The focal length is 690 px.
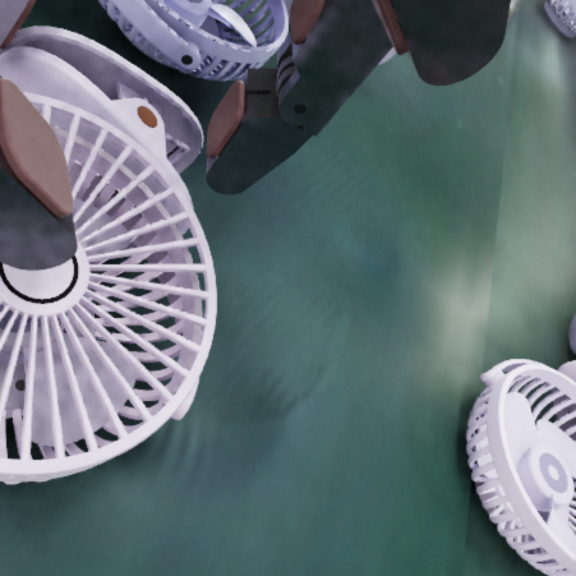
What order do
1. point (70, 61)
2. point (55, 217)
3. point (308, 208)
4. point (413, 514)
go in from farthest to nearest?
point (308, 208), point (413, 514), point (70, 61), point (55, 217)

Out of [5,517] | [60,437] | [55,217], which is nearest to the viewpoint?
[55,217]

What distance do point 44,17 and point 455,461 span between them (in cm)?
37.0

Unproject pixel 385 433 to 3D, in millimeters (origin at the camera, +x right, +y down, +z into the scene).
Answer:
(58, 87, 411)

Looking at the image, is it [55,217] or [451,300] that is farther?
[451,300]

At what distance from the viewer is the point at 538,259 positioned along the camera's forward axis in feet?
2.296

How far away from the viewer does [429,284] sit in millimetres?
528

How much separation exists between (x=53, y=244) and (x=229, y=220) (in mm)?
243

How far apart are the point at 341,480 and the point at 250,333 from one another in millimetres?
94

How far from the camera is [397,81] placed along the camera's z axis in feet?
2.224

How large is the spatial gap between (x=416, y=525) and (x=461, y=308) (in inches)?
7.93

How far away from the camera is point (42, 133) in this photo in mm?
179

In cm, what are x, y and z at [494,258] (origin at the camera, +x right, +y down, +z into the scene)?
(18.9, -2.6, 64.2)

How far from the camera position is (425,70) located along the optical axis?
165mm

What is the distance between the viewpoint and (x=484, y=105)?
790 mm

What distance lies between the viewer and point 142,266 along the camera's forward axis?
9.93 inches

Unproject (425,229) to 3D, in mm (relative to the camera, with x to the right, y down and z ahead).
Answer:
(111, -47, 567)

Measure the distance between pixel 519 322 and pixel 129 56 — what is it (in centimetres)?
38.8

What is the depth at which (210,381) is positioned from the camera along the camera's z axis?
13.70 inches

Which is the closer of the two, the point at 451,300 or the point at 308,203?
the point at 308,203

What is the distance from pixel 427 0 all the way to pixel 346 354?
0.972ft

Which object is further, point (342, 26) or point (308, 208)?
point (308, 208)

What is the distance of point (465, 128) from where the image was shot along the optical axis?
72.3 cm
